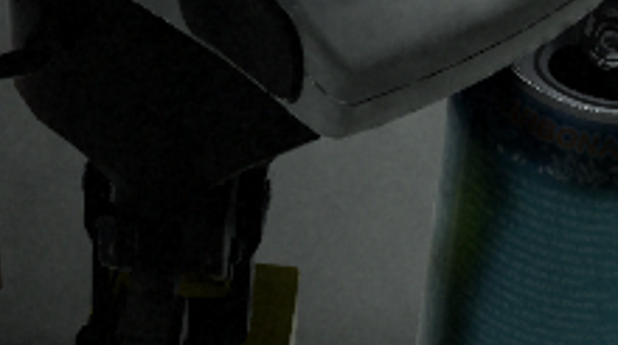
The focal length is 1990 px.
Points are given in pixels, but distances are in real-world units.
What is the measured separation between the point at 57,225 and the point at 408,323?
0.109m

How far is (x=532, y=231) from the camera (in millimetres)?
409

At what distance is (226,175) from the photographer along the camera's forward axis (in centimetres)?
40.0

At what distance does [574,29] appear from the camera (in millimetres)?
414

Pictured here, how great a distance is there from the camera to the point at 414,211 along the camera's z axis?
0.603 meters

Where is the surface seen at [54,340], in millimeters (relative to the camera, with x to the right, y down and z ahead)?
(-71, 47, 560)

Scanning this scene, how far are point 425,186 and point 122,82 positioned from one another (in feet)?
0.785

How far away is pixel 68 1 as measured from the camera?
374 millimetres

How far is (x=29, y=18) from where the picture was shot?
0.388 metres

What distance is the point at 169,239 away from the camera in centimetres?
41.1

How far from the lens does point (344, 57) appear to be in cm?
31.7

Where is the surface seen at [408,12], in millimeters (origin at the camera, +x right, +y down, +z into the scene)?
(16, -26, 323)

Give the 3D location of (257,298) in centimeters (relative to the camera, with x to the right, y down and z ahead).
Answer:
(-1.3, 3.1, 49.5)

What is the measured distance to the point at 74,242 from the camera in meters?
0.587
